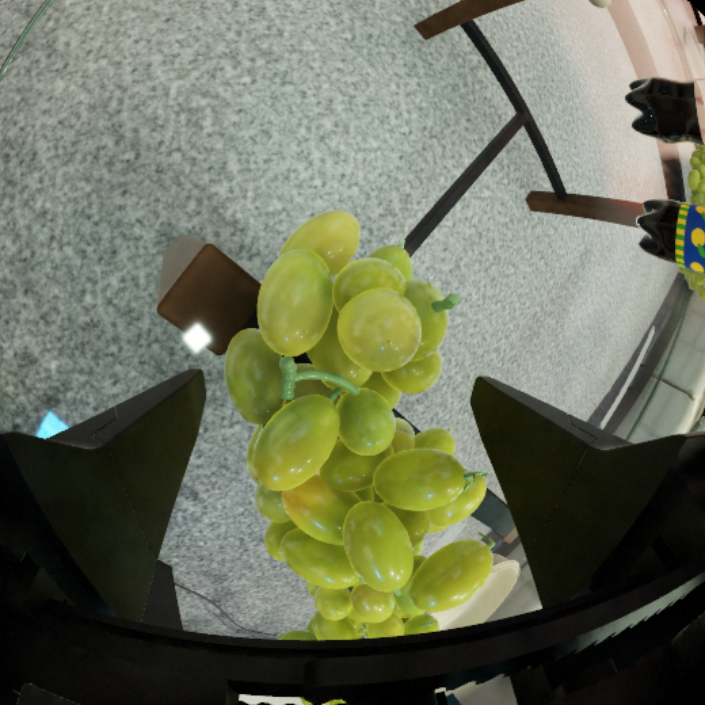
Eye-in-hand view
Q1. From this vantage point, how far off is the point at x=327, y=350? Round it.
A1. Approximately 0.11 meters

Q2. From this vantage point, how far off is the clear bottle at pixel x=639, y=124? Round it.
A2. Approximately 0.21 meters

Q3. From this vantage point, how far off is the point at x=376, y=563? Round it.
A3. Approximately 0.09 meters

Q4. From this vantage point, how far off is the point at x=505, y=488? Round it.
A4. Approximately 0.09 meters

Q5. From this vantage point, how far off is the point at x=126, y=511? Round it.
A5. Approximately 0.06 meters

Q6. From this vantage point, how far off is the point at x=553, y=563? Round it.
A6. Approximately 0.07 meters

